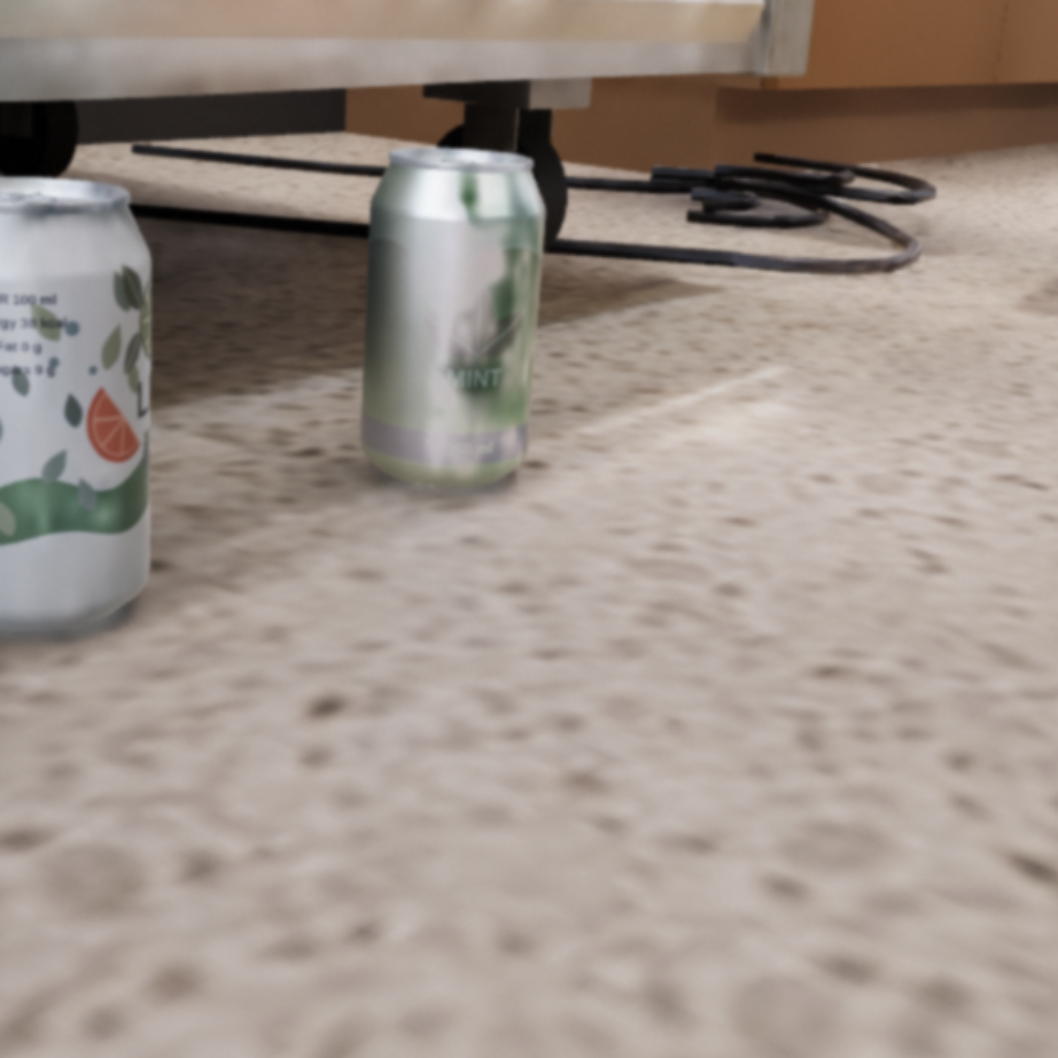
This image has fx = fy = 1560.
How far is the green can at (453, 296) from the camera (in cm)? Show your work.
Physical span ≈ 13.3 cm
Edges: (445, 486), (460, 148)
Span in the image = sqrt((460 - 445)^2 + (486 - 148)^2) = 338 px
Depth = focal length * physical span / span in the image = 1560 * 13.3 / 338 = 61.4 cm
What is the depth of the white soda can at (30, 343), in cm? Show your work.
Physical span ≈ 12.9 cm
Edges: (30, 177), (30, 631)
Span in the image = 631 - 177 = 454 px
Depth = focal length * physical span / span in the image = 1560 * 12.9 / 454 = 44.3 cm
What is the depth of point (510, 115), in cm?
101.5
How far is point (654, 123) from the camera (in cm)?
170.0
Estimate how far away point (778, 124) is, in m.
1.76
